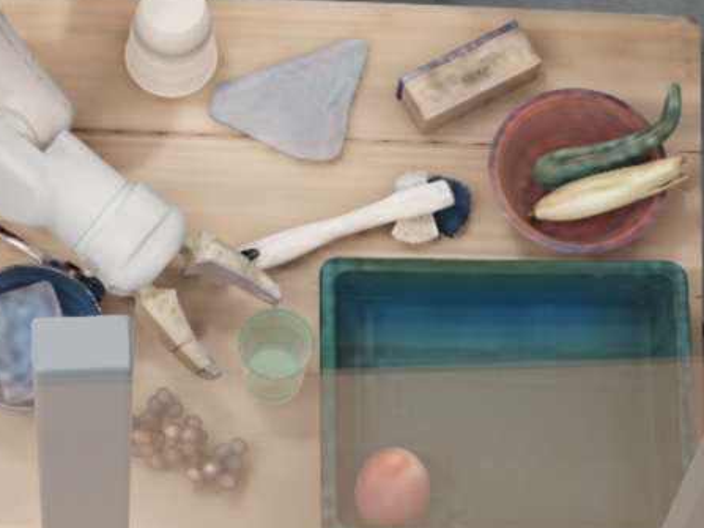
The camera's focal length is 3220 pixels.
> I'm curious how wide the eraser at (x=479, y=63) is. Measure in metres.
Around 0.06m.
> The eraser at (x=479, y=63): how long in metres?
Around 0.13m.
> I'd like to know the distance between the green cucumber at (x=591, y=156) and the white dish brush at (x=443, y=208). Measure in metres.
Around 0.14m.
